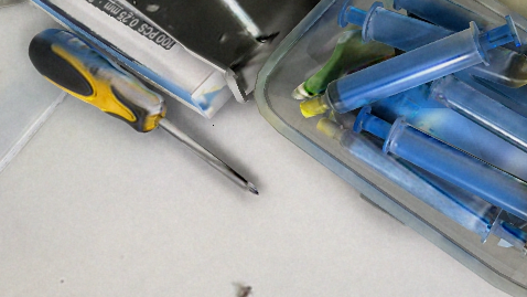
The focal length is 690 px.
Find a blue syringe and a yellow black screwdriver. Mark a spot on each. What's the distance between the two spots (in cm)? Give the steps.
Blue syringe: pixel (434, 56), depth ≈ 30.5 cm
Yellow black screwdriver: pixel (94, 76), depth ≈ 38.8 cm
Difference in the image plane ≈ 18.1 cm
Depth difference = 38.8 - 30.5 = 8.3 cm
Straight-line distance = √(difference in the image plane² + depth difference²) = √(18.1² + 8.3²) = 19.9 cm
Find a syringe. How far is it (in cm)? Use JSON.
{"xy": [508, 198], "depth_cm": 29.4}
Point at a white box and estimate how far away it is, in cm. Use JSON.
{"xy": [89, 6], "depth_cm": 39.9}
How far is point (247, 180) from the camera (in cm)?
37.5
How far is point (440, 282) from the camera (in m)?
0.349
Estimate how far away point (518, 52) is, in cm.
32.3
